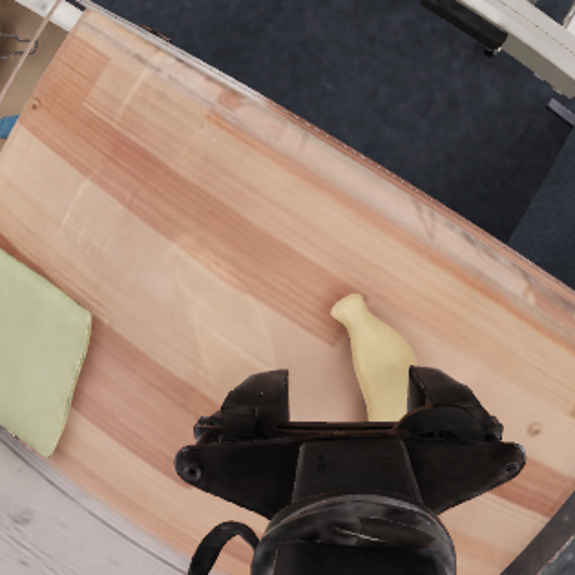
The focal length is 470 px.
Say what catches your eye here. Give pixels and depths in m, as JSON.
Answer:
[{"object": "green cloth", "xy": [11, 362], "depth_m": 0.247}]

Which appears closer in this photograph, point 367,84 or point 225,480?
point 225,480

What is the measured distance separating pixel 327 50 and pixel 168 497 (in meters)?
0.720

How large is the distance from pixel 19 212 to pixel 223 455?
19.7cm

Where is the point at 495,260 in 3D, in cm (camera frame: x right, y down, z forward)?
(10.3, -1.2, 21.4)

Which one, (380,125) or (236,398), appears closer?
(236,398)

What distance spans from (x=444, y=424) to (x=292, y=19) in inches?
30.73

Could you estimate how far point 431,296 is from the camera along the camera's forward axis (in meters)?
0.220

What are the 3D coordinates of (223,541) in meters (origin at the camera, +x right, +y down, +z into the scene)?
(-0.018, 0.066, 0.109)

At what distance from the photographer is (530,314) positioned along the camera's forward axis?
21.6 cm

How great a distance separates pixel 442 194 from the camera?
2.415 ft

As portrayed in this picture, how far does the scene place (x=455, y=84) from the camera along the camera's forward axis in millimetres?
706

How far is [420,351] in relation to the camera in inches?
8.84

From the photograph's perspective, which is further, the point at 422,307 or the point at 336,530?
the point at 422,307

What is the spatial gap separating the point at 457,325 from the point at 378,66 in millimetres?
637

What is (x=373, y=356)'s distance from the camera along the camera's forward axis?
0.660 ft

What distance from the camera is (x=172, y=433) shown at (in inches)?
9.68

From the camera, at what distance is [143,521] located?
0.847 ft
